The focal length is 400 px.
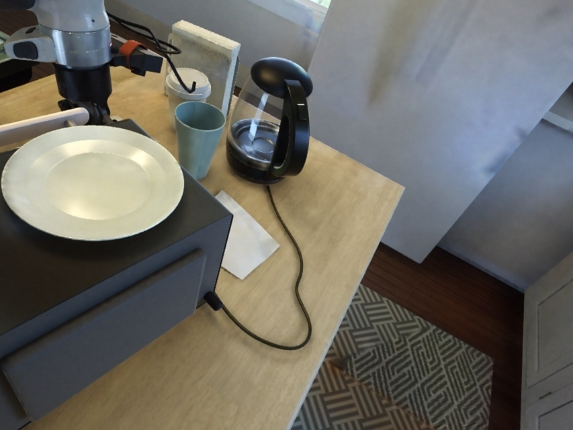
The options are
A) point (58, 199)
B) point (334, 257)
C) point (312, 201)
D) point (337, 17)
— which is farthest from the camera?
point (337, 17)

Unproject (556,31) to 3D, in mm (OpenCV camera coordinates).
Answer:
(837, -569, 1269)

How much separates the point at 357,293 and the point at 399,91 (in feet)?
2.91

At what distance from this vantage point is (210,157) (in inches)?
29.61

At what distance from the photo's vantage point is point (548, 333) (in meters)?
1.70

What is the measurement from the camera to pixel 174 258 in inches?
16.97

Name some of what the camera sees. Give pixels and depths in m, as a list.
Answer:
- electric glass kettle (273,89): 0.691 m
- teal cup (199,117): 0.758 m
- black power cord (308,319): 0.627 m
- white plate (105,173): 0.439 m

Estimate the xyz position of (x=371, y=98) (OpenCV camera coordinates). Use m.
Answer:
(0.346, -0.473, 1.647)

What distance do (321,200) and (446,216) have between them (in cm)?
113.3

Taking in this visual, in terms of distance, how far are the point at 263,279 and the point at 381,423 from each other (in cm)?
109.6

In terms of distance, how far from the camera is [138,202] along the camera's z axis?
1.390 ft

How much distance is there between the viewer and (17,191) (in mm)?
383

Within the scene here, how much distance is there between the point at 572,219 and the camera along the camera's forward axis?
1.78 metres

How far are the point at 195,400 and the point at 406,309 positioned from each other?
152.5 cm

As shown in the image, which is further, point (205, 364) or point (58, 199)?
point (205, 364)

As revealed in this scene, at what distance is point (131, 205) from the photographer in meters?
0.42

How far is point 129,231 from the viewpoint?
0.38 metres

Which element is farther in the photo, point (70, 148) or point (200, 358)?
point (200, 358)
